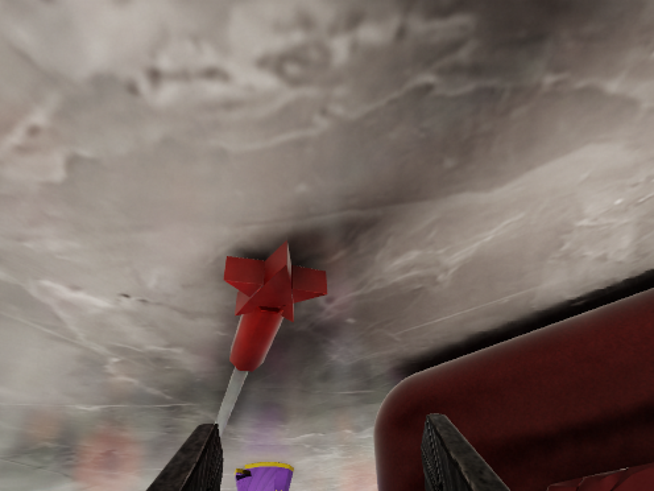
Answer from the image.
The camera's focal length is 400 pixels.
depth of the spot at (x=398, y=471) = 0.161 meters
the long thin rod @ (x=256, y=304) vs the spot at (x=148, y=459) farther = the spot at (x=148, y=459)
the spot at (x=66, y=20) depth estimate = 0.081 meters
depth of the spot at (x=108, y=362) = 0.183 meters
